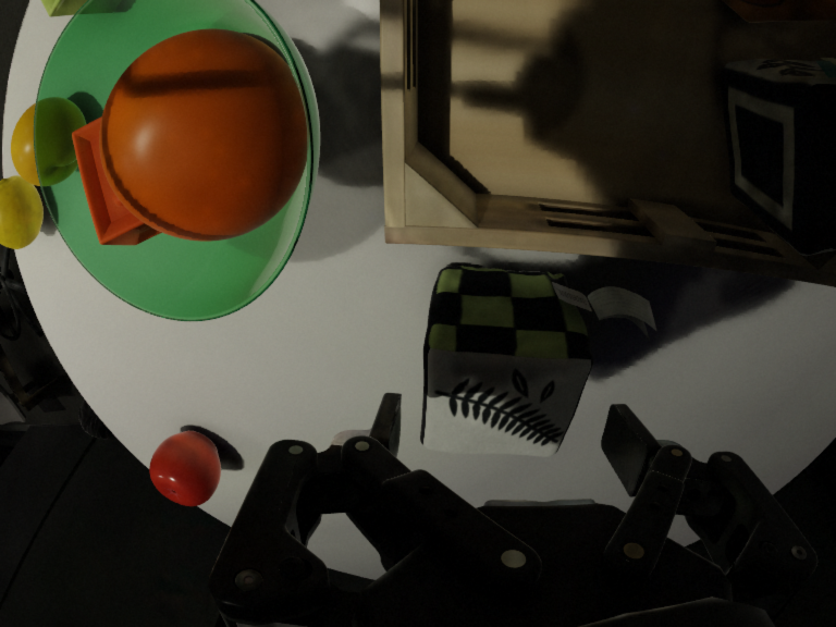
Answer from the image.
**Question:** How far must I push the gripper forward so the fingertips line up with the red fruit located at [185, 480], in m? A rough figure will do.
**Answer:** Something like 0.10m.

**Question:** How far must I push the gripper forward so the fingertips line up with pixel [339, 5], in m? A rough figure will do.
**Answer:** Something like 0.03m.

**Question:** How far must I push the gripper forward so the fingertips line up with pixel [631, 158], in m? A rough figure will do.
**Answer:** Something like 0.05m.

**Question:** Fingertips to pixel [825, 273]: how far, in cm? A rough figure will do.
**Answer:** Close to 21cm.

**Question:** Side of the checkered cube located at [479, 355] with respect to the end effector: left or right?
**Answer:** Left, judging by the image.

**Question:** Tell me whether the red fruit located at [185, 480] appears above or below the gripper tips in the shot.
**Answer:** In the shot, the red fruit located at [185, 480] is below the gripper tips.

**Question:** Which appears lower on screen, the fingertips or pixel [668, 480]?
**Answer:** Pixel [668, 480] is lower in the picture.

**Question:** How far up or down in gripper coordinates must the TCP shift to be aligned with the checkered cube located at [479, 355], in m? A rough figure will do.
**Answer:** It's 0.02m up in the gripper's frame.

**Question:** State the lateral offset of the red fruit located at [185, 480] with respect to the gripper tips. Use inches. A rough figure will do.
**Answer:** About 10in left.

